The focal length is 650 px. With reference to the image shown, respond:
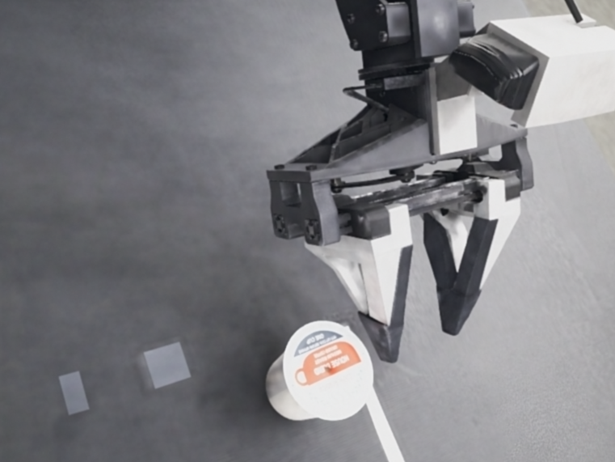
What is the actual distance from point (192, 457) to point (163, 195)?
0.489 feet

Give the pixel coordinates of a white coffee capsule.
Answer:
(330, 379)

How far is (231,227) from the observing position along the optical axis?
1.292 feet

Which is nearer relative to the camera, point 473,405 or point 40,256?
point 40,256

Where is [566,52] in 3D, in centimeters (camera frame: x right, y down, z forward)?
(9.4, -6.5, 23.5)

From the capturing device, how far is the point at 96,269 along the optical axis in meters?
0.349

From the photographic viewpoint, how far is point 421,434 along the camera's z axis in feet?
1.276

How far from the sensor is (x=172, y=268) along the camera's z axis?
367 millimetres

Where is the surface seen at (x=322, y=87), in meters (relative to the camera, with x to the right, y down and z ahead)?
(0.011, -0.105, 0.474)

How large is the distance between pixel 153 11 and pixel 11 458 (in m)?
0.291

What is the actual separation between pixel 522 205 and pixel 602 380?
141mm

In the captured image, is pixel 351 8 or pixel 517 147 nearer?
pixel 351 8

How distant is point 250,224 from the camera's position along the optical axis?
40.0cm

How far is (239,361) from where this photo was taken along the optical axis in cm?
36.1

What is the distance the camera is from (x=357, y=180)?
1.480 feet

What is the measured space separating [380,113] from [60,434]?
22.2cm

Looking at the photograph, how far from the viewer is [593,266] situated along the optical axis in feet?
1.691

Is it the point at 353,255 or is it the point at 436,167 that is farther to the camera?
the point at 436,167
